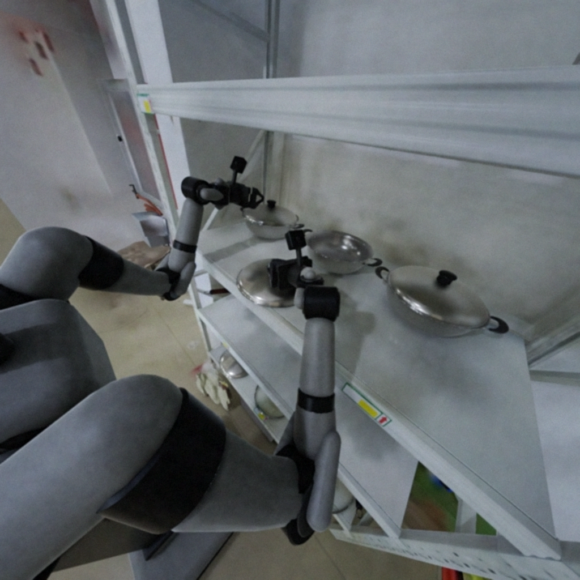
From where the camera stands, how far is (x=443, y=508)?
0.737 meters

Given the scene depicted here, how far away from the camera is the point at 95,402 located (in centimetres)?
13.7

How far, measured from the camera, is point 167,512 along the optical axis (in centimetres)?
14.1

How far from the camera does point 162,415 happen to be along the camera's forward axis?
14.7cm

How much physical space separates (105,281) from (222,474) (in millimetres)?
384

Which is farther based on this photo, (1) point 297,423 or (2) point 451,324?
(2) point 451,324

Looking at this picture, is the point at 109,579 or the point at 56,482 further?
the point at 109,579

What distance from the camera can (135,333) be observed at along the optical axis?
1.708 metres

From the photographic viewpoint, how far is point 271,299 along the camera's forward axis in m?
0.510

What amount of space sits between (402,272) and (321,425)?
1.503 ft

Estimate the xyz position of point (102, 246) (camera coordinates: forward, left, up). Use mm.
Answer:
(344, 343, 79)

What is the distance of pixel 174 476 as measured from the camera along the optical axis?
0.466 feet

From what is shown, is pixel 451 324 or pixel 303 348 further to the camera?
pixel 451 324

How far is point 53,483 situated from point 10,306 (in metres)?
0.302

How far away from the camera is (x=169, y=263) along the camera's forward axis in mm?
560

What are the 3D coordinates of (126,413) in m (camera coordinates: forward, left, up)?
(0.134, 0.117, -0.088)

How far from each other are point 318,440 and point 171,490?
208 millimetres
